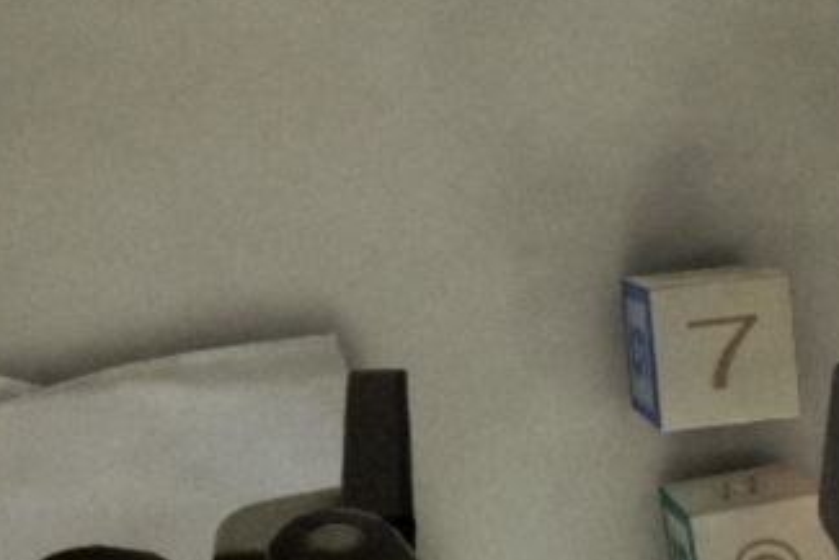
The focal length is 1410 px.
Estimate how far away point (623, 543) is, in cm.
32.6
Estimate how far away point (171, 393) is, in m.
0.313
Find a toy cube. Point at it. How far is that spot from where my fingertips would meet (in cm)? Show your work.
Where the fingertips would meet: at (610, 432), depth ≈ 17.3 cm
Toy cube: at (695, 365), depth ≈ 29.2 cm
Ahead = object depth - fingertip depth = 29.2 - 17.3 = 11.9 cm
Right of the fingertips ≈ 3.3 cm
Down from the fingertips ≈ -0.4 cm
Total distance = √(ahead² + right² + down²) = √(11.9² + 3.3² + (-0.4)²) = 12.4 cm
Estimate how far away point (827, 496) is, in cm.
17.0
